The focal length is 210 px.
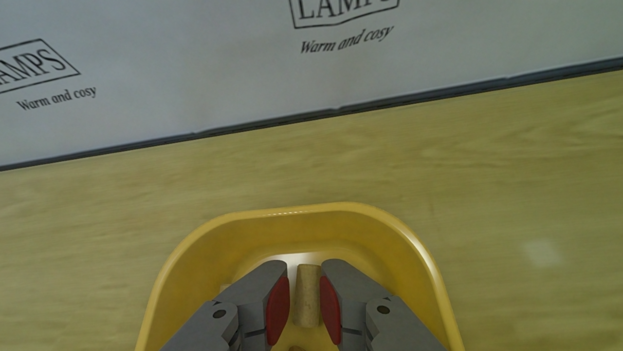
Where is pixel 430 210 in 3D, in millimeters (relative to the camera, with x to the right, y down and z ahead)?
(106, 32, 192)

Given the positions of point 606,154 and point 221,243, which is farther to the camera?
point 606,154

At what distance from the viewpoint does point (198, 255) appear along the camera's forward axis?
0.150m

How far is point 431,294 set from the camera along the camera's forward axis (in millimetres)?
112

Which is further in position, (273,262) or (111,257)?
(111,257)

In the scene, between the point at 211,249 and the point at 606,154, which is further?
the point at 606,154

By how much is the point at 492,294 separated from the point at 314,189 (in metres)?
0.161

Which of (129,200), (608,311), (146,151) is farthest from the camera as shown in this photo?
(146,151)

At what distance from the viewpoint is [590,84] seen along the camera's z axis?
0.759 feet

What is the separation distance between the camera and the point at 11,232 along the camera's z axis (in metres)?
0.250

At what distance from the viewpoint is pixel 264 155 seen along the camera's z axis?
24.9 centimetres

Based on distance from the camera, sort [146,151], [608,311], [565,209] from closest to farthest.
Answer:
[608,311] → [565,209] → [146,151]

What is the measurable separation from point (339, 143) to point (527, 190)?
0.570ft

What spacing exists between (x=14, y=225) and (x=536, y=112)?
1.968 feet

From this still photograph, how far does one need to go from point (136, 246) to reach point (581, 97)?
48.7 centimetres

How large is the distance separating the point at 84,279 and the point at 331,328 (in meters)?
0.248

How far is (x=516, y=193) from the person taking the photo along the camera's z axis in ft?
0.619

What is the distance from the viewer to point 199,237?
0.142m

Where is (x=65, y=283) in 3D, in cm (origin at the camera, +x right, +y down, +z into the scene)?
(-24.1, 10.6, 21.0)

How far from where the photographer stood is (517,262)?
0.165m

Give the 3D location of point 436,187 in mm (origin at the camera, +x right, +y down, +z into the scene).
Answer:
(118, 11, 202)

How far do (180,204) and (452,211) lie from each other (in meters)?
0.271

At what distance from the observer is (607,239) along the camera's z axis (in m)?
0.163
